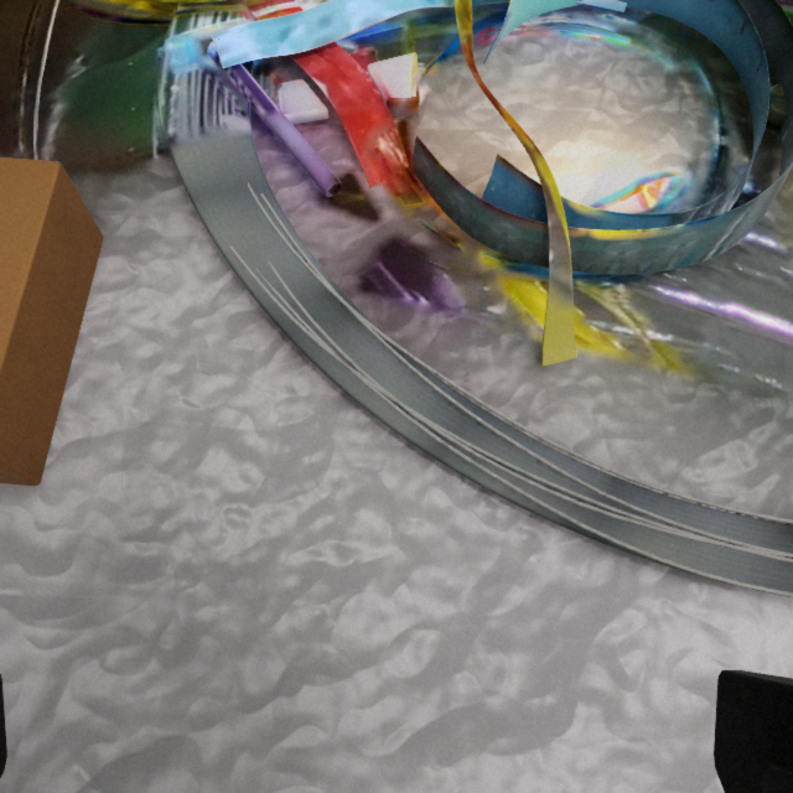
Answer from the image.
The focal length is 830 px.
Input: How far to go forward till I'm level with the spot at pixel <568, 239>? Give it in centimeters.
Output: Roughly 11.9cm ahead of the tips.
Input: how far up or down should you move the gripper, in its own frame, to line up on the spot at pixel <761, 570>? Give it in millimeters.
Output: For the arm to point straight at the spot at pixel <761, 570>, its up/down shift in the gripper frame is 12mm down.
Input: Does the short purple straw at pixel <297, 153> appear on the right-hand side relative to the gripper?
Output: no
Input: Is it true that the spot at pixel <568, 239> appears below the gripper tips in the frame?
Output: No.
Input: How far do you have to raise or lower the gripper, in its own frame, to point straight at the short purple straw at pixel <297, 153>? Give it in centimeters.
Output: The up/down move of the end effector in its own frame that lines it up with the short purple straw at pixel <297, 153> is 9.8cm up.
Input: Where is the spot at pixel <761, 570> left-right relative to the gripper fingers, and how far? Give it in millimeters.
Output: 96mm right to line up with the spot at pixel <761, 570>.
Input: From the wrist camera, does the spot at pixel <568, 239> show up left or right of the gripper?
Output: The answer is right.
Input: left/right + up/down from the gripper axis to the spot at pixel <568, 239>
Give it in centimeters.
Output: The sideways and vertical offset from the gripper's axis to the spot at pixel <568, 239> is 5.1cm right and 7.1cm up.
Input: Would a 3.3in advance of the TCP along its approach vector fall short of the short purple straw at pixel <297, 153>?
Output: yes
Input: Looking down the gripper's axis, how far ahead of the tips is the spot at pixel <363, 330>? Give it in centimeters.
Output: About 12.5cm, forward only.
